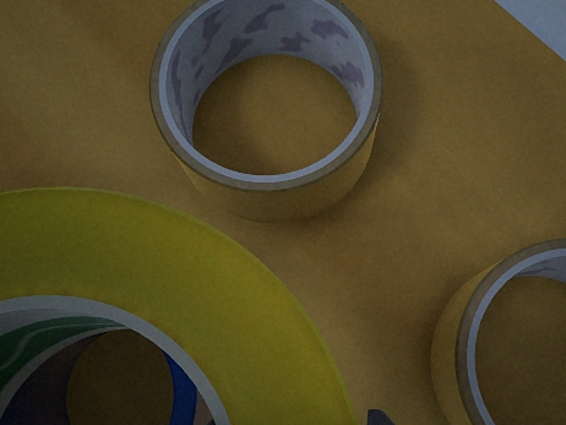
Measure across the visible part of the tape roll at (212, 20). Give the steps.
Actual size ≈ 8.9 cm
Edge pixels: (178, 161), (368, 32)
Apparent size = √((368 - 178)² + (161 - 32)²) = 230 px
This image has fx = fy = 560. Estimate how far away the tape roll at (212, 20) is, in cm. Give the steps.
Distance = focal length · actual size / apparent size = 560 · 8.9 / 230 = 21.7 cm
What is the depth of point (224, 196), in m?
0.220
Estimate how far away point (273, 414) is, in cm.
10.9
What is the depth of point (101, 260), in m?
0.115
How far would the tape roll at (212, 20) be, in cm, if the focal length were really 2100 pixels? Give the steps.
Distance = focal length · actual size / apparent size = 2100 · 8.9 / 230 = 81.3 cm
